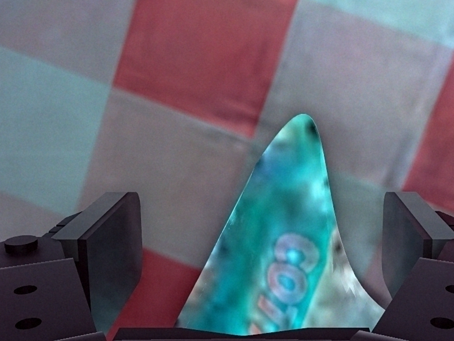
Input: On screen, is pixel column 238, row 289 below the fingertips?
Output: Yes.
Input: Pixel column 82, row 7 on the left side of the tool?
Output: yes
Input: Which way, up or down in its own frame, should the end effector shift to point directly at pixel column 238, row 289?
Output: Shift down.
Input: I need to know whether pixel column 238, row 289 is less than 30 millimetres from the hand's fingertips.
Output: yes
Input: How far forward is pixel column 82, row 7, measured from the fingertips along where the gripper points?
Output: 2.6 centimetres from the fingertips.
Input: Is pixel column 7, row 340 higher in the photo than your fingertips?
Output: No.
